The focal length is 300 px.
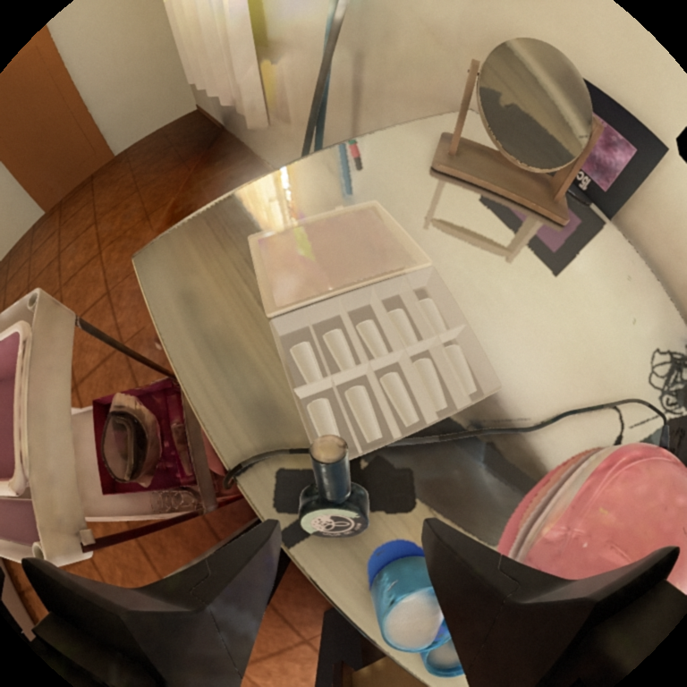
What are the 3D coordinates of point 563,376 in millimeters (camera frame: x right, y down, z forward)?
(202, 30, 225)

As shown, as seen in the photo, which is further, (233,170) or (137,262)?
(233,170)

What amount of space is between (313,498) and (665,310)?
513 millimetres

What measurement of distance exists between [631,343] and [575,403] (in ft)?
0.447

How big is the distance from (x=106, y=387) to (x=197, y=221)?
1.228 metres

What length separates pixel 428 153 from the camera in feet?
1.072

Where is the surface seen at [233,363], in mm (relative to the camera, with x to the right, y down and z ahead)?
(-88, 16, 229)

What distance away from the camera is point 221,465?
0.590m

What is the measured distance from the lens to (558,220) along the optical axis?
287mm

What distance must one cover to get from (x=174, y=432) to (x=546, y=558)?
0.496m

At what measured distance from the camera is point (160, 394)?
0.450 meters

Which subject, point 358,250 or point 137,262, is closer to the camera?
point 358,250

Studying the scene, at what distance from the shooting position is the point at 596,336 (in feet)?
0.784

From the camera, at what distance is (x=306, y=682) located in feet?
2.070

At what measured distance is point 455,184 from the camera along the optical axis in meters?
0.305

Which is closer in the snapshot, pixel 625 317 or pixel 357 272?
pixel 357 272

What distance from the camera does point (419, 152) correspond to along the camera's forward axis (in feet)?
1.072
